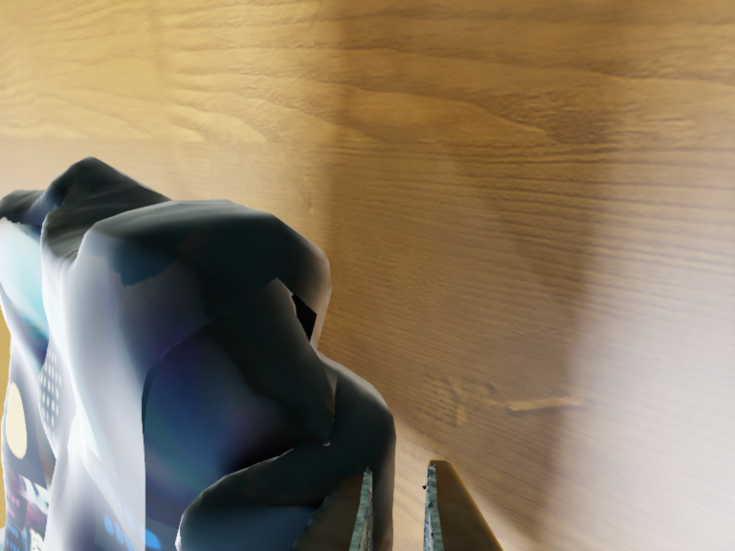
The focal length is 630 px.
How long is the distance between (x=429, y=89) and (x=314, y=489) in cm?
19.4

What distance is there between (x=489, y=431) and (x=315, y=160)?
0.147 m

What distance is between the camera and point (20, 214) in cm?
18.3

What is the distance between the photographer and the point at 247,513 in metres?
0.078

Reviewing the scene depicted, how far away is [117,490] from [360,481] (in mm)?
52

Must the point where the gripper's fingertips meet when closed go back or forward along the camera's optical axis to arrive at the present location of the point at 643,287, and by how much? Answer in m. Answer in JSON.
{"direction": "forward", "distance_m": 0.108}

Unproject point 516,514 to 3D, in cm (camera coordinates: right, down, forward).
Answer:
(6.1, 9.8, 25.9)

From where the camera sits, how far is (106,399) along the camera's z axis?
0.341 ft

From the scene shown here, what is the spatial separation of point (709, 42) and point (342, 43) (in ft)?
0.486

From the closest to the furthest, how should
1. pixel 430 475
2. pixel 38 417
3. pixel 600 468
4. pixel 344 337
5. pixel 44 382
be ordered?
pixel 430 475 < pixel 44 382 < pixel 38 417 < pixel 600 468 < pixel 344 337

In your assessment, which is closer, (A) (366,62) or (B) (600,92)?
(B) (600,92)

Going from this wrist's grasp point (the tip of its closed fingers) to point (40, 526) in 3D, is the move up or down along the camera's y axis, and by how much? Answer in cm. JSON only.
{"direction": "down", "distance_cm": 5.7}

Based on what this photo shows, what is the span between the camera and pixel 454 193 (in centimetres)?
24.7

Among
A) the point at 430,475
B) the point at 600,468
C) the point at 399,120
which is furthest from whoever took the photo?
the point at 399,120

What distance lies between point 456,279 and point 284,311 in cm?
16.5

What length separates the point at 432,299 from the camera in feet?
0.874

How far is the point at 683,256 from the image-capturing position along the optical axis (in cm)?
19.1

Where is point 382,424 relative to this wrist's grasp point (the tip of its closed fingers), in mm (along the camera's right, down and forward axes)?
(-2, -11, 0)

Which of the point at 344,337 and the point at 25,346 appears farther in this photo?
the point at 344,337

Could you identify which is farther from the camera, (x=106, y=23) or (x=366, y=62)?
(x=106, y=23)

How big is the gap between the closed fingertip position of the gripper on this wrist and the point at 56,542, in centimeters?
9.8

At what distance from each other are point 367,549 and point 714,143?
0.522 ft

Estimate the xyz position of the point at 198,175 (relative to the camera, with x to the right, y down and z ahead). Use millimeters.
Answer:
(-101, -60, 377)

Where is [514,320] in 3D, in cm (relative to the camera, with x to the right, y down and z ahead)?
(5.6, 1.7, 23.9)

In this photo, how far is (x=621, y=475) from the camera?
0.221 metres

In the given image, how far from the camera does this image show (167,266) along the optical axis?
0.095 meters

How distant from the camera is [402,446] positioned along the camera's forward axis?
0.982ft
